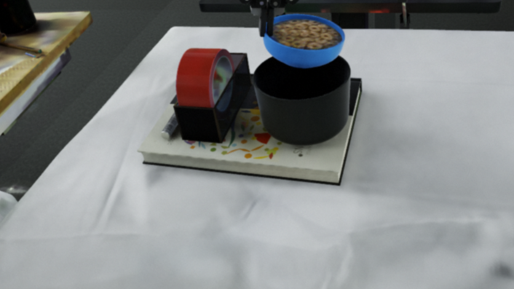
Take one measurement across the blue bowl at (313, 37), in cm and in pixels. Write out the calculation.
Physical size ~ 9.6 cm
Edge pixels: (265, 33), (342, 49)
Apparent size = sqrt((342 - 265)**2 + (49 - 33)**2) = 79 px
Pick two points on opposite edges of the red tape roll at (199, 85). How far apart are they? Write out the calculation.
Physical size ~ 8.1 cm
Edge pixels: (204, 106), (206, 48)
Apparent size = sqrt((206 - 204)**2 + (106 - 48)**2) = 58 px
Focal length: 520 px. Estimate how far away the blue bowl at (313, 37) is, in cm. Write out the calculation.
Distance = focal length * physical size / apparent size = 520 * 9.6 / 79 = 63.2 cm
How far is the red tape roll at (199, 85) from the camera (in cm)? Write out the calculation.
Distance = focal length * physical size / apparent size = 520 * 8.1 / 58 = 72.6 cm
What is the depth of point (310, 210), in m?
0.63
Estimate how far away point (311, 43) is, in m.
0.63
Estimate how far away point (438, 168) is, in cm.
65.2
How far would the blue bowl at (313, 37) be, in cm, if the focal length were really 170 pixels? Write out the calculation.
Distance = focal length * physical size / apparent size = 170 * 9.6 / 79 = 20.7 cm
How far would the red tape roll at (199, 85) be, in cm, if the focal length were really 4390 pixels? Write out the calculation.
Distance = focal length * physical size / apparent size = 4390 * 8.1 / 58 = 613.1 cm
